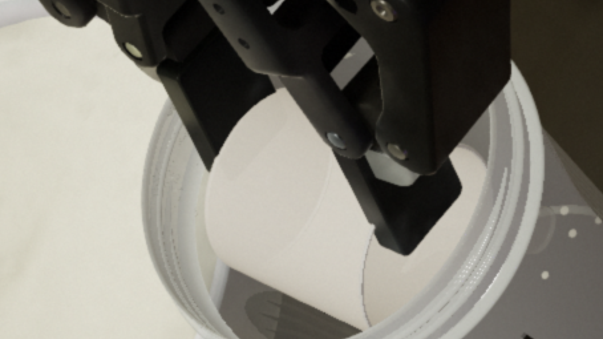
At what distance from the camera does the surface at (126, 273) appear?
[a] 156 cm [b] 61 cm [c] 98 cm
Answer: b
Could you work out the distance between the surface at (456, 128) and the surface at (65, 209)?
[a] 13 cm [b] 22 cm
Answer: b
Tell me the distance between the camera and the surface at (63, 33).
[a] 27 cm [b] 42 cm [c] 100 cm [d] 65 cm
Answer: d
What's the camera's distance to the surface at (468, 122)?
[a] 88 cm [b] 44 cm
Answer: b
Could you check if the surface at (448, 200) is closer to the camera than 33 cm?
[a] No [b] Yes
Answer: a
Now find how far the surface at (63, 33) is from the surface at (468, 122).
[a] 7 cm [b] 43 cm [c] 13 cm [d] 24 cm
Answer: d
